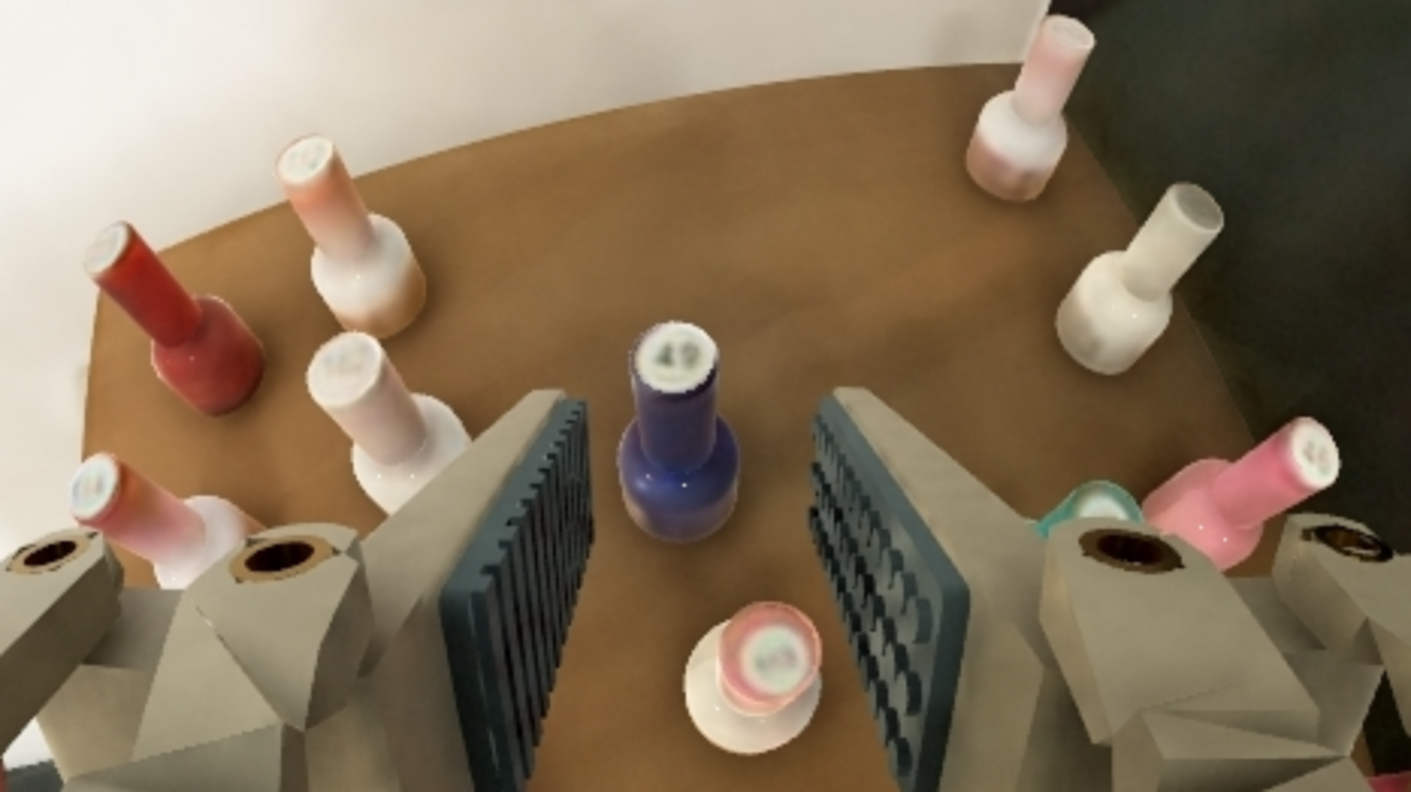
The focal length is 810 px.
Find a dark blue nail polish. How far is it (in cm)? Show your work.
Location: (714, 500)
Endpoints: (622, 481), (736, 477)
Size in pixels = sqrt((736 - 622)**2 + (481 - 477)**2) = 114 px
True size ~ 2.6 cm
Distance from the camera = focal length * true size / size in pixels = 810 * 2.6 / 114 = 18.5 cm
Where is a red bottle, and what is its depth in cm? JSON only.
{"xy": [225, 367], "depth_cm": 19.6}
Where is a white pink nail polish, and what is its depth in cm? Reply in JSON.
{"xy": [1019, 146], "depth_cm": 22.8}
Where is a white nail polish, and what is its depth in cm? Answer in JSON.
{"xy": [1137, 306], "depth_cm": 20.4}
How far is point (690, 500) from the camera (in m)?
0.182
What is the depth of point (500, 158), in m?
0.248
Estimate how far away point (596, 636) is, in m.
0.199
